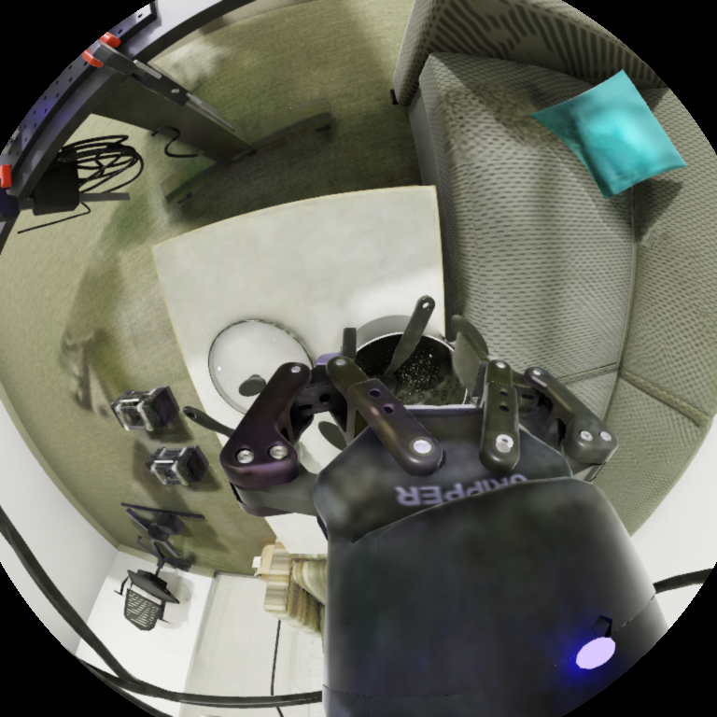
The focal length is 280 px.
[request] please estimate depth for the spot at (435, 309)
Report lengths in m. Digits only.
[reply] 0.508
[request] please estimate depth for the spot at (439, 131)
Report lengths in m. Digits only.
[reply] 0.444
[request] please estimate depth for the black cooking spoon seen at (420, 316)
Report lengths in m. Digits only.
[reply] 0.372
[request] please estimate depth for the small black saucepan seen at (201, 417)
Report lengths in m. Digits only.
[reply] 0.486
